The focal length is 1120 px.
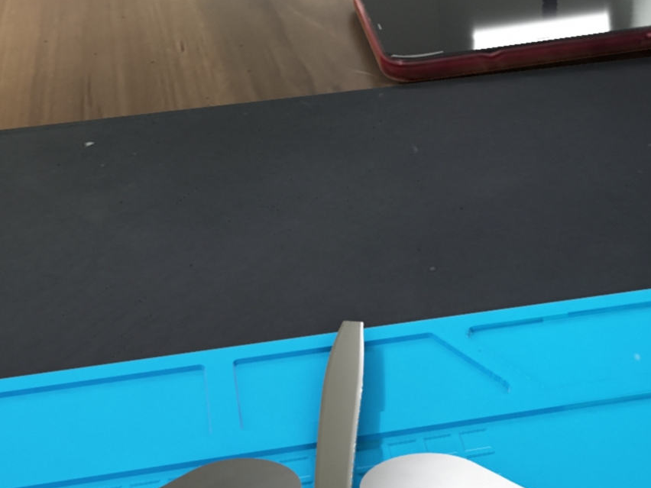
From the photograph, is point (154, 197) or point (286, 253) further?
point (154, 197)

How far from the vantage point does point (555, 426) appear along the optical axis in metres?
0.239

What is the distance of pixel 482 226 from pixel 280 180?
6.3 cm

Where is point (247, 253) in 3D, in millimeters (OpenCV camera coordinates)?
(-21, 2, 303)

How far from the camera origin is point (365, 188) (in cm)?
32.6

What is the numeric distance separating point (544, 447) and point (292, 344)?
2.57 inches

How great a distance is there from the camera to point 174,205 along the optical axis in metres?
0.324

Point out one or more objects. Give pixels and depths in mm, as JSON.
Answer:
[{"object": "curved metal tweezers", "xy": [348, 378], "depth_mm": 244}]

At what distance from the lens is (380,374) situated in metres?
0.257

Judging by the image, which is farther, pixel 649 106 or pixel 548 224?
pixel 649 106

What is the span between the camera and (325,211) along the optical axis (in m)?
0.317

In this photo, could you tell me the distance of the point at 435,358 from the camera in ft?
0.853

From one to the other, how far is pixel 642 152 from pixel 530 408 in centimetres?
12.1

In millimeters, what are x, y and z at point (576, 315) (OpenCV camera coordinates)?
(61, 17, 269)

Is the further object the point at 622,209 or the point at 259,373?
the point at 622,209

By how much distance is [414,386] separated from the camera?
9.95 inches

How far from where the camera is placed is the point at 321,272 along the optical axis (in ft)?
0.963

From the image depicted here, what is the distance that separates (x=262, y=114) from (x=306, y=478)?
0.162 m
